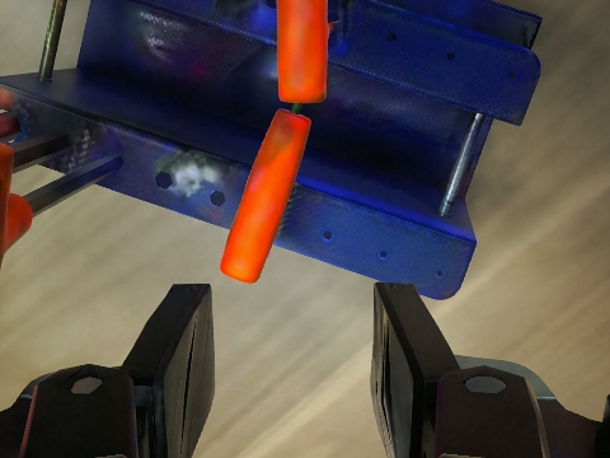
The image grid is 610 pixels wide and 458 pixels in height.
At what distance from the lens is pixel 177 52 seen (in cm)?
35.7

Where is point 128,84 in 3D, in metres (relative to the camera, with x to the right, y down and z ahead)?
(-0.082, -0.067, 0.363)

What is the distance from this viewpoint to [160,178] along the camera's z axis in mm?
337

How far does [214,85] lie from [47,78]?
3.02 inches

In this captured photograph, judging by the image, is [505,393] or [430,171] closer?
[505,393]

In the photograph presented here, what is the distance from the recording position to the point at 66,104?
28.8 centimetres

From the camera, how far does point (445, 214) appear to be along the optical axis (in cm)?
30.1

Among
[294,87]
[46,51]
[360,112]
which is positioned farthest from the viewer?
[360,112]

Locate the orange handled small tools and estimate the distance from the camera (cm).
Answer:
(299,29), 21.4 cm

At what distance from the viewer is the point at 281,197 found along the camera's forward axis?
244 mm

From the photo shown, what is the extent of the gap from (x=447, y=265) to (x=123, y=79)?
179 millimetres

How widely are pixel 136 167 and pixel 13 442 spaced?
0.672 feet

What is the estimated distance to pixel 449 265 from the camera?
0.921 feet

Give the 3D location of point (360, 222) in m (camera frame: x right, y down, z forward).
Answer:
(0.020, -0.003, 0.281)

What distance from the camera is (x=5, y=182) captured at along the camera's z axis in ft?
0.61

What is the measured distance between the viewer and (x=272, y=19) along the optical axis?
269 mm

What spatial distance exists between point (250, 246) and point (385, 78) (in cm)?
7.6

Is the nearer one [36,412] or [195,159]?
[36,412]
